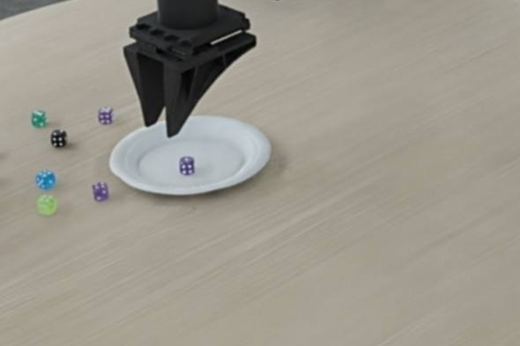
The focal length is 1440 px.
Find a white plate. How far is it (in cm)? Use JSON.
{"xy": [245, 150], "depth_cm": 142.5}
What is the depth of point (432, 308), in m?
1.173
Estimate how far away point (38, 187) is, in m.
1.397
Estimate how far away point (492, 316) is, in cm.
115.8
